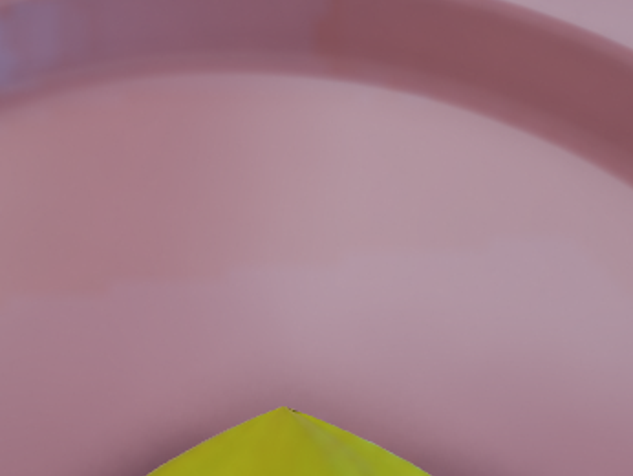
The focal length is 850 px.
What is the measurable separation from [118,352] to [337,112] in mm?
37

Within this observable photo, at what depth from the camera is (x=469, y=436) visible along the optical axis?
0.095 m

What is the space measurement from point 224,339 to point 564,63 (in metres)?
0.048

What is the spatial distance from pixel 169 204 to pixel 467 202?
34 millimetres

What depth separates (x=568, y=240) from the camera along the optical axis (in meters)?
0.099

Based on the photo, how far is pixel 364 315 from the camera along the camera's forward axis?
0.317 feet

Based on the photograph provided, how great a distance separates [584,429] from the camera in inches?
3.79

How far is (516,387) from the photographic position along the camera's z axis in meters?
0.096

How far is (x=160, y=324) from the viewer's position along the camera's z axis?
0.095 meters

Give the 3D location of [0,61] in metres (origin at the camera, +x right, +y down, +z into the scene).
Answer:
(-0.035, -0.020, 0.095)

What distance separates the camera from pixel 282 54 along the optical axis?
9.9 cm

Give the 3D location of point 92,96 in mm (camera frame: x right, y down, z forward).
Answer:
(-26, -16, 98)

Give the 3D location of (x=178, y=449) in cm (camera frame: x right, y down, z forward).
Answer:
(-1.5, 2.4, 9.3)

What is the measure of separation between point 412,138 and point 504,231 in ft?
0.049

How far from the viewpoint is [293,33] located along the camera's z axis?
0.098m

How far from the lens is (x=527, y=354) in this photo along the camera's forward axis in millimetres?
97
